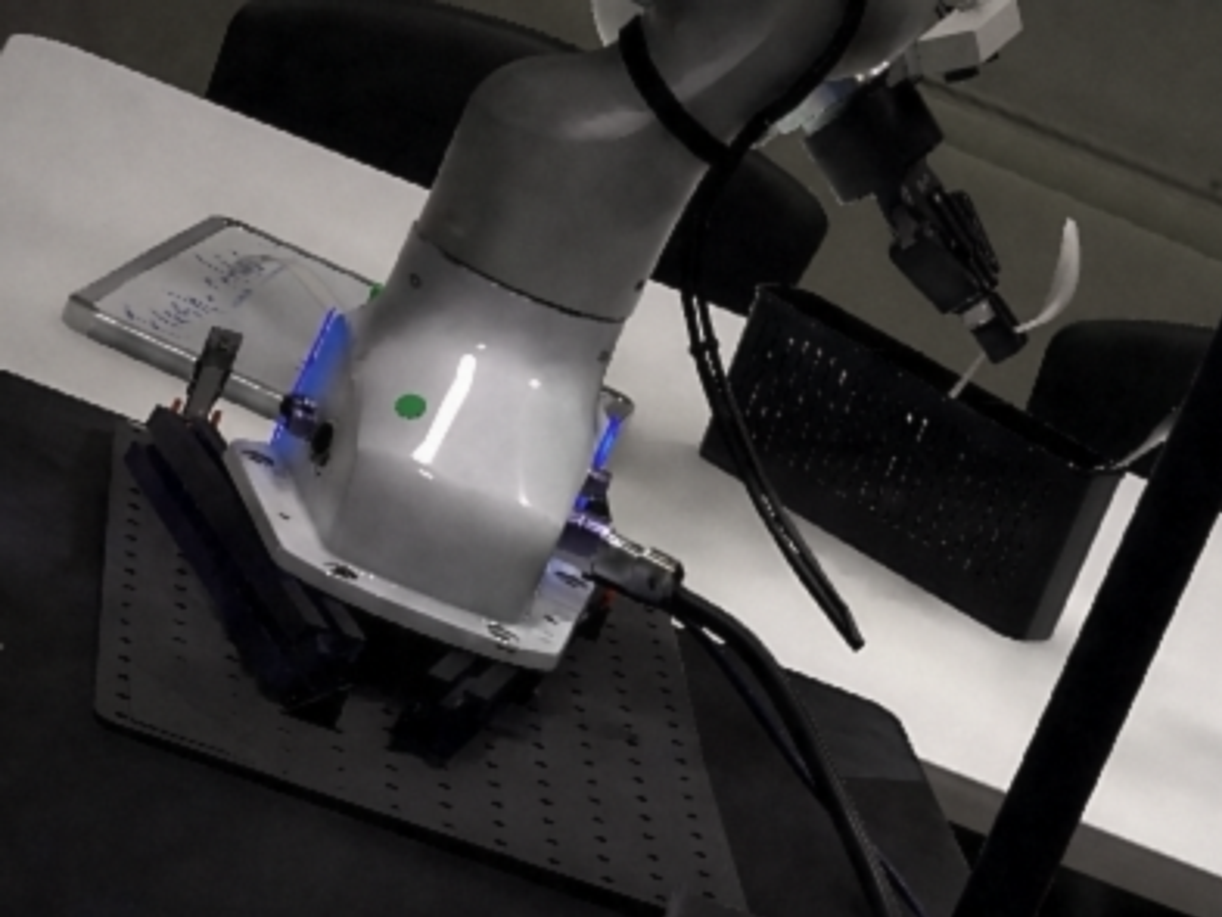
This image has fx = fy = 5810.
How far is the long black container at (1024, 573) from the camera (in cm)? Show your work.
Real span: about 25.9 cm
Edges: (733, 357), (1084, 565)
Span in pixels = sqrt((1084 - 733)^2 + (565 - 357)^2) = 408 px
Distance = focal length * real span / span in pixels = 5810 * 25.9 / 408 = 368.8 cm
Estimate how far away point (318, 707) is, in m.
2.581
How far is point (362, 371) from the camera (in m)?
2.696
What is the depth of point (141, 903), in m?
2.310
